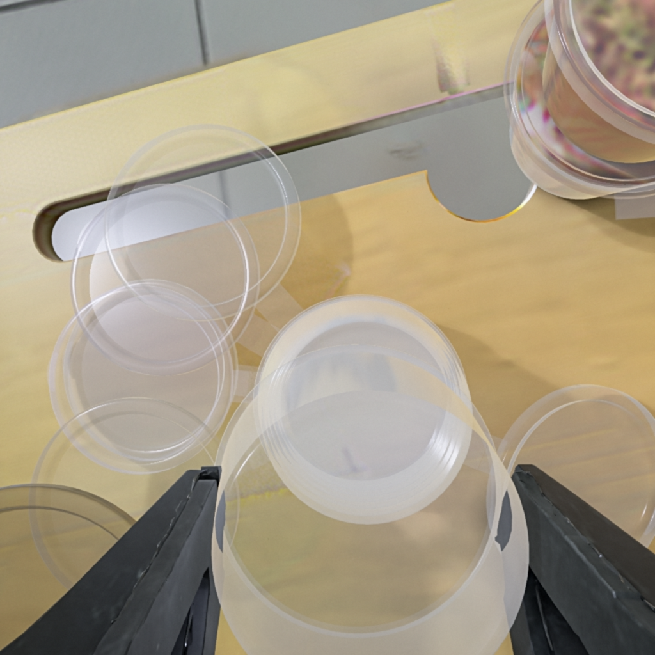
Q1. Range to the empty cup at (362, 437)? Measure in centimetres. Answer in a sentence.
A1. It's 6.9 cm away.

Q2. Quick one: depth of pixel (599, 348)? Measure in centimetres. Tell me briefly.
A2. 15.5 cm, roughly.

Q3. Judging from the image, how far is the empty cup at (362, 437) from pixel (487, 6)? Measure in centimetres. Tell me briefly.
A3. About 14.7 cm apart.

Q4. What is the distance between pixel (599, 348) and pixel (64, 118), measured point to point? Measure in centimetres. Answer in a sentence.
A4. The distance is about 17.6 cm.

Q5. Which has more distance from the camera: pixel (80, 32) or pixel (650, 226)? Answer in a sentence.
A5. Pixel (80, 32), it's more distant.

Q6. What's the distance from my viewpoint to pixel (487, 6)? Measure in centimetres. Tell me briefly.
A6. 16.0 cm from the camera.

Q7. Pixel (496, 209) is less than 25 cm from camera, true?
A7. no

Q8. Which has more distance from the camera: pixel (64, 118) or pixel (185, 7)? Answer in a sentence.
A8. Pixel (185, 7) is the farther one.

